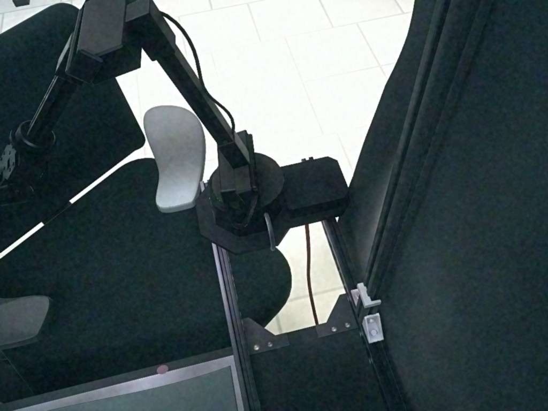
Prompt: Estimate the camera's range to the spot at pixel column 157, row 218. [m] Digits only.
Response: 1.016

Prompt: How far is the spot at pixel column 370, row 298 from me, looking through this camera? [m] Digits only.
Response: 0.542

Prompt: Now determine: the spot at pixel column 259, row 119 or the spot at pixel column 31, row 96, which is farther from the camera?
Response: spot at pixel column 259, row 119

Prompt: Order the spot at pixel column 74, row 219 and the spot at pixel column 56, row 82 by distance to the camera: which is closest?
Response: spot at pixel column 56, row 82

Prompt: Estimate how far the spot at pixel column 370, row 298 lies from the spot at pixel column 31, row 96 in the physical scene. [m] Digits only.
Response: 0.713

